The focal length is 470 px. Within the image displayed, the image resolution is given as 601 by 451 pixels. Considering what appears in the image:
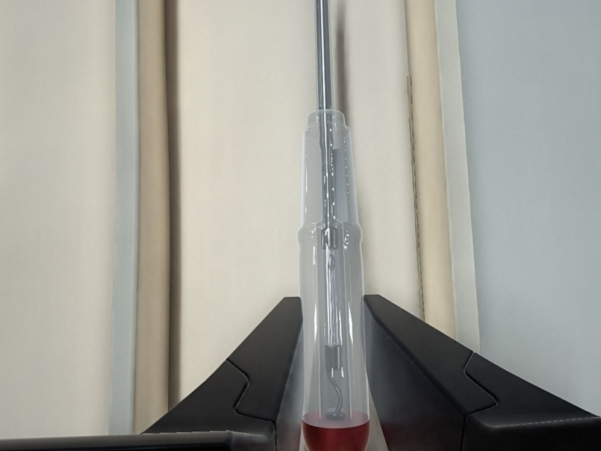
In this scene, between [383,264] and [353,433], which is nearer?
[353,433]

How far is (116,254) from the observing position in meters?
0.117

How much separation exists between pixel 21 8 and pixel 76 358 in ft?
0.367

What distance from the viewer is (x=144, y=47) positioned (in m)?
0.130

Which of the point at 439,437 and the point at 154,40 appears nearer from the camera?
the point at 439,437

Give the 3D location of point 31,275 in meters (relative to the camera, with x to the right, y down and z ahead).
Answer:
(-0.080, 0.015, 0.140)

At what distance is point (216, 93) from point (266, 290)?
0.064 metres

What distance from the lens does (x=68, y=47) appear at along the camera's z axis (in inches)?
5.87

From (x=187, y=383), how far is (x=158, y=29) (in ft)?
0.351

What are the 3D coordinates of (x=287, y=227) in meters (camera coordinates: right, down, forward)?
(-0.004, 0.001, 0.144)

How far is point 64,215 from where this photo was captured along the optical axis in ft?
0.468

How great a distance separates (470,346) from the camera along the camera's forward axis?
11.5 cm

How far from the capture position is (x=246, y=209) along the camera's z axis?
14.4 cm

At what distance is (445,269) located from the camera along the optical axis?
0.122 meters

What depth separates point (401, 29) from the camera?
15.2 centimetres

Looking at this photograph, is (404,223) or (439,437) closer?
(439,437)

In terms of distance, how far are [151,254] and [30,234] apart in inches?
1.74

